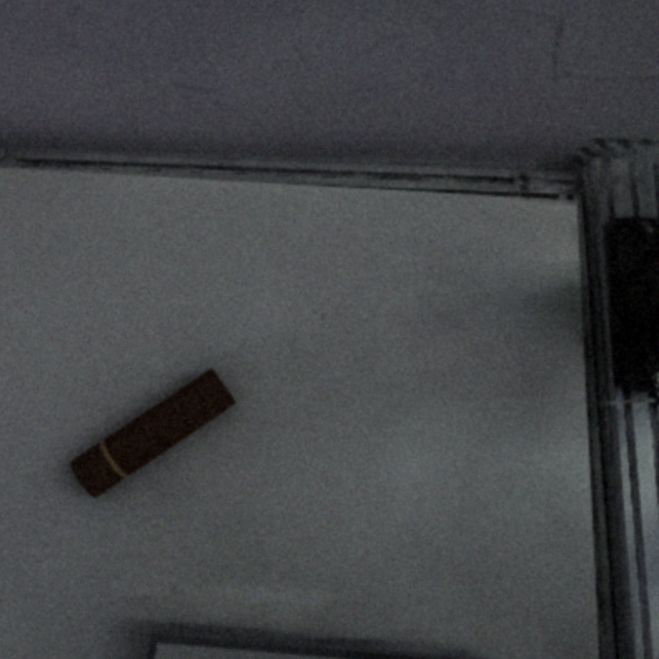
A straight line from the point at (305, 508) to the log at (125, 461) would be 190 mm long.
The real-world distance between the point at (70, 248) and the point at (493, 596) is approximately 589 mm.
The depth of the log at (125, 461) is 577 mm.
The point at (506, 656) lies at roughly 617 mm from the camera.
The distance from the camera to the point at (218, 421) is 637 mm.
